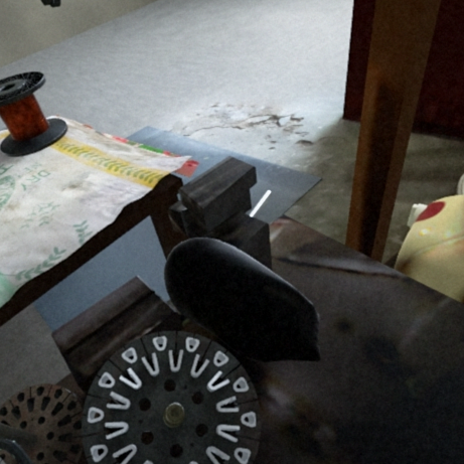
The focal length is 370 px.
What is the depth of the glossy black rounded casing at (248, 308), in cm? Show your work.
Real size: about 16.5 cm
Endpoints: (169, 253), (320, 357)
Apparent size = sqrt((320 - 169)^2 + (357 - 253)^2) = 183 px
Distance from the camera = focal length * real size / apparent size = 370 * 16.5 / 183 = 33.4 cm
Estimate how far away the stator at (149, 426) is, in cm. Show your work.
Real size: about 12.4 cm
Endpoints: (81, 426), (260, 426)
Apparent size = 260 - 81 = 179 px
Distance from the camera = focal length * real size / apparent size = 370 * 12.4 / 179 = 25.6 cm
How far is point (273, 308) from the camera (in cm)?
31.5
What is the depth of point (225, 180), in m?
0.362
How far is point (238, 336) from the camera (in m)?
0.313
